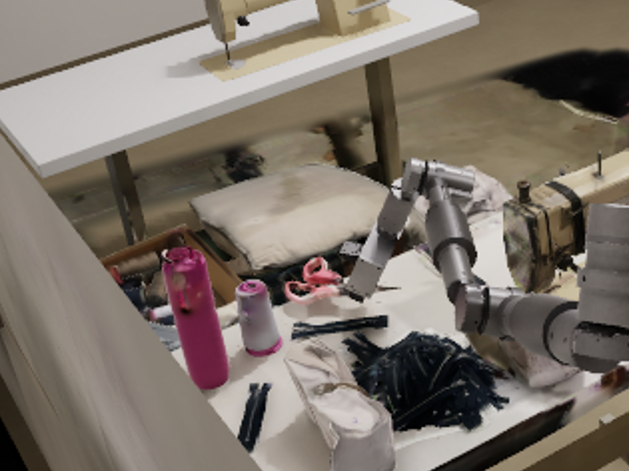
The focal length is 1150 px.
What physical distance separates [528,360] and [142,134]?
1.307 metres

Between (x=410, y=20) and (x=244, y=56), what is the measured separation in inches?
17.63

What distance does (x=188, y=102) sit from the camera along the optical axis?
278.1cm

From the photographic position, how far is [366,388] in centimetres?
174.5

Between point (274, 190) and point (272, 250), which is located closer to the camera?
point (272, 250)

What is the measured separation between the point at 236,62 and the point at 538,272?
141.4 centimetres

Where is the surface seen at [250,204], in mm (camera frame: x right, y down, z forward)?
(-145, -70, 2636)

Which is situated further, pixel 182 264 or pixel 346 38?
pixel 346 38

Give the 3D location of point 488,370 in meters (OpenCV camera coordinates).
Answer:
(0.264, 0.205, 1.748)

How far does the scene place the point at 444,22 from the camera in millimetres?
2985

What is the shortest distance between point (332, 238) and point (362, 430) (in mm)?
997

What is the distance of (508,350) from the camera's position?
67.72 inches

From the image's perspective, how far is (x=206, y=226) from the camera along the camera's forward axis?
2.636 metres

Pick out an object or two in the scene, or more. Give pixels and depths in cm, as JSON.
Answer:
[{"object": "white cushion", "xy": [244, 220], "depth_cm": 255.4}, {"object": "pink snips", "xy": [316, 294], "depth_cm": 194.4}, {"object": "pink bottle", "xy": [194, 280], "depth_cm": 171.2}, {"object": "white thread cone", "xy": [254, 326], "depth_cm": 184.2}, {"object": "zipper", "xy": [300, 326], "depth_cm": 191.1}]

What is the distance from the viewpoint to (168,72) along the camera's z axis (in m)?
2.958

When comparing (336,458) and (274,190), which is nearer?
(336,458)

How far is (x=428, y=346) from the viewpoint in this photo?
1.762 meters

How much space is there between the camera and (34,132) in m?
2.760
